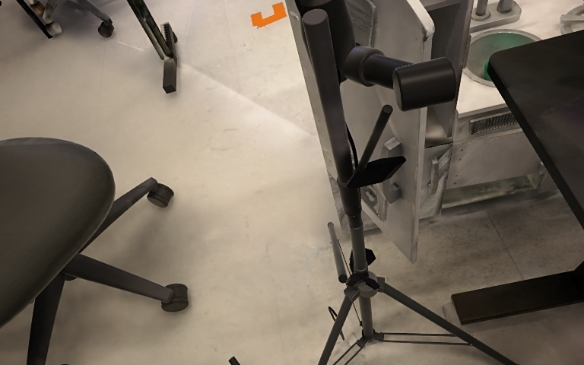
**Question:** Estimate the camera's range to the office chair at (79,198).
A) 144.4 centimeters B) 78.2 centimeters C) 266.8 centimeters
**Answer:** B)

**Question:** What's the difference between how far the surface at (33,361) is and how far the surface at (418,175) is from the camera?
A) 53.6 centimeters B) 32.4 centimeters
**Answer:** A)

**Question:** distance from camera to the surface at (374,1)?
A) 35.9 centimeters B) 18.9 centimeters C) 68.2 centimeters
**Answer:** A)

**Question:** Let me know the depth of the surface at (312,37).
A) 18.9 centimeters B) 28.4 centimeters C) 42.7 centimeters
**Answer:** B)

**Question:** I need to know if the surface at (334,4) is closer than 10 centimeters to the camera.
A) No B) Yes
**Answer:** A)

